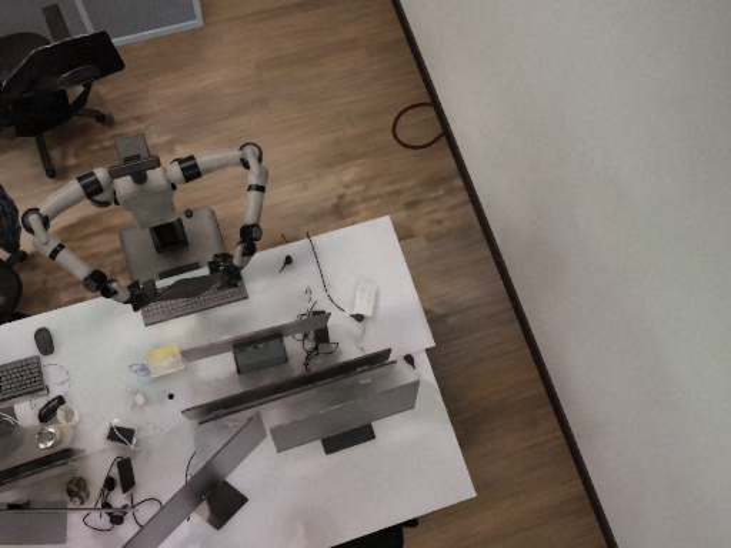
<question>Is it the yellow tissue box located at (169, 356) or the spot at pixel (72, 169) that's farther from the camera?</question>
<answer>The spot at pixel (72, 169) is more distant.</answer>
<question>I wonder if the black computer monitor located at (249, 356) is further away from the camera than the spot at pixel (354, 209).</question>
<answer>No</answer>
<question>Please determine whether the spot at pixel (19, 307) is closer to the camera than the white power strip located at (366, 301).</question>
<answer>No</answer>
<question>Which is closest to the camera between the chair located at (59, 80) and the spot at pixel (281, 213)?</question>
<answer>the chair located at (59, 80)</answer>
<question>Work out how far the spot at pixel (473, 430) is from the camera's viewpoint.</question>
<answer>The depth is 4.11 metres.</answer>
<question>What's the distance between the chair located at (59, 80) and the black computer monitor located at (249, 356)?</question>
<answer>Somewhere around 1.32 metres.</answer>
